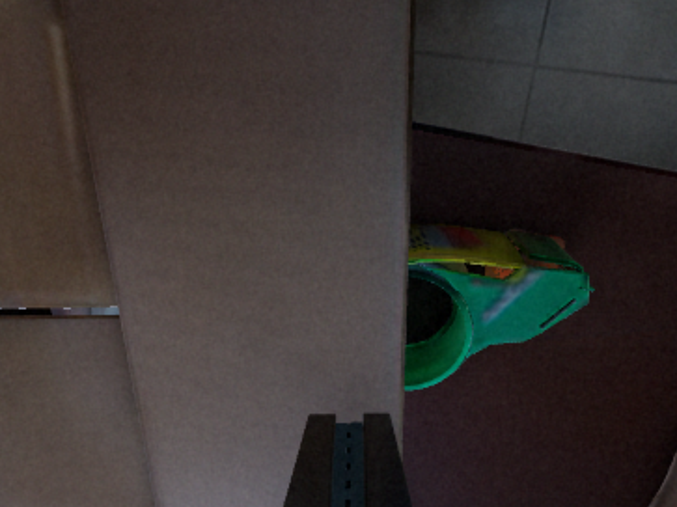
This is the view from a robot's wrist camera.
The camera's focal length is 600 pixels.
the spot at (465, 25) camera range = 102.7 cm
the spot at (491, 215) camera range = 36.2 cm
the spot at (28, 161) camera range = 15.7 cm
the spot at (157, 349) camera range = 16.3 cm
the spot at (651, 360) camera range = 38.8 cm
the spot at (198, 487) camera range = 17.2 cm
